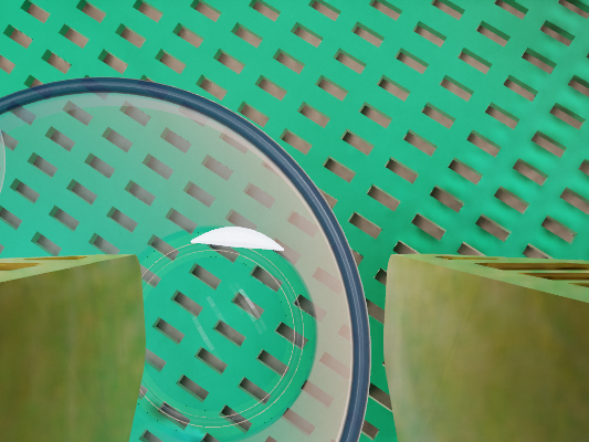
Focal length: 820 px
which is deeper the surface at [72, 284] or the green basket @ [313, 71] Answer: The green basket @ [313, 71].
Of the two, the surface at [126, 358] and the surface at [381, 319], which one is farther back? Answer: The surface at [381, 319].
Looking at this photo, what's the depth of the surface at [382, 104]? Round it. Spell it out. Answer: Nineteen centimetres.
